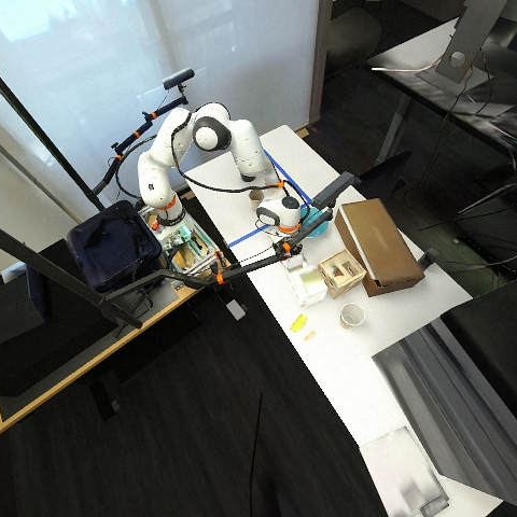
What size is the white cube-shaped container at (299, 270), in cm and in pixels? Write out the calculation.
Physical size ≈ 22.8 cm
Edge pixels: (293, 256), (316, 302)
Size in pixels = sqrt((316 - 293)^2 + (302 - 256)^2) = 51 px
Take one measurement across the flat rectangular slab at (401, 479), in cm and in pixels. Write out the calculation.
Physical size ≈ 19.5 cm
Edge pixels: (378, 491), (429, 465)
Size in pixels = sqrt((429 - 378)^2 + (491 - 465)^2) = 57 px
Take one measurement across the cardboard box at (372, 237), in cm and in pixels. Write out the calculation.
Physical size ≈ 44.1 cm
Edge pixels: (355, 202), (399, 290)
Size in pixels = sqrt((399 - 355)^2 + (290 - 202)^2) = 98 px
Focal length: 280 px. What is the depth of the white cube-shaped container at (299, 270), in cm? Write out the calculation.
Depth = focal length * physical size / size in pixels = 280 * 22.8 / 51 = 125.2 cm
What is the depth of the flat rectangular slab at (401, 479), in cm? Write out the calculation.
Depth = focal length * physical size / size in pixels = 280 * 19.5 / 57 = 95.8 cm
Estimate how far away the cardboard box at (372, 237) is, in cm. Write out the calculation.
Depth = focal length * physical size / size in pixels = 280 * 44.1 / 98 = 126.0 cm
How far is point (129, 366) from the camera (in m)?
1.748
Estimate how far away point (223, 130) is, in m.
0.861
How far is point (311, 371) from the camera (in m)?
1.120
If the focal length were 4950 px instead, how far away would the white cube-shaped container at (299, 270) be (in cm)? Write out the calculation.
Depth = focal length * physical size / size in pixels = 4950 * 22.8 / 51 = 2212.9 cm
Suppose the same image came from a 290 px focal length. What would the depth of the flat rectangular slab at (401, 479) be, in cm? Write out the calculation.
Depth = focal length * physical size / size in pixels = 290 * 19.5 / 57 = 99.2 cm
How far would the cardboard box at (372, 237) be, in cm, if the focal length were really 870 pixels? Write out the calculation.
Depth = focal length * physical size / size in pixels = 870 * 44.1 / 98 = 391.5 cm
